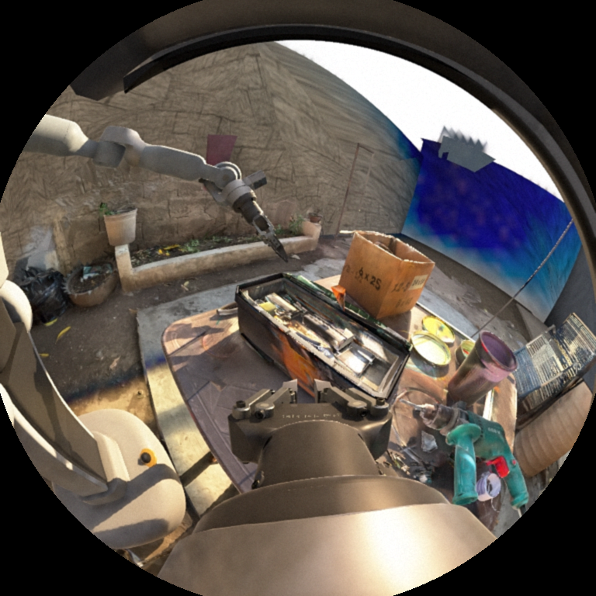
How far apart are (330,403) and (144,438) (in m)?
0.813

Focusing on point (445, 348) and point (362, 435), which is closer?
point (362, 435)

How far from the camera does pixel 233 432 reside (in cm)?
9.5

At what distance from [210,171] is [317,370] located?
523mm

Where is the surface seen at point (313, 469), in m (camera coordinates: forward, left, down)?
(0.046, -0.004, 0.047)

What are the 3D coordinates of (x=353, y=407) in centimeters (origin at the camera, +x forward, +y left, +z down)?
(10.5, -3.0, 6.0)

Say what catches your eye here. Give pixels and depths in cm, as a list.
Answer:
- pale yellow lid (432,344): 51.2 cm
- yellow round lid (427,323): 60.2 cm
- open brown box (376,273): 53.5 cm
- teal electric drill (482,438): 21.4 cm
- open toolbox (274,351): 36.6 cm

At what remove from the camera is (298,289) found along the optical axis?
1.469 ft

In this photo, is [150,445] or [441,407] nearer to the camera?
[441,407]

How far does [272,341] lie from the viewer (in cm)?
35.8

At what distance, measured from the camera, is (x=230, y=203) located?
0.501 m

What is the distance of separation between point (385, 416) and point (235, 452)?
0.280 ft

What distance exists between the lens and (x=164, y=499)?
0.366m

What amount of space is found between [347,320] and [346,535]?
0.381 m

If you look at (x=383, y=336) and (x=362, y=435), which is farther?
(x=383, y=336)

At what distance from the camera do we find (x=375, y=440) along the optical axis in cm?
8.7

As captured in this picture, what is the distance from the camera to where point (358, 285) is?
23.82 inches

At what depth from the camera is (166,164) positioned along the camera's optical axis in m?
0.391
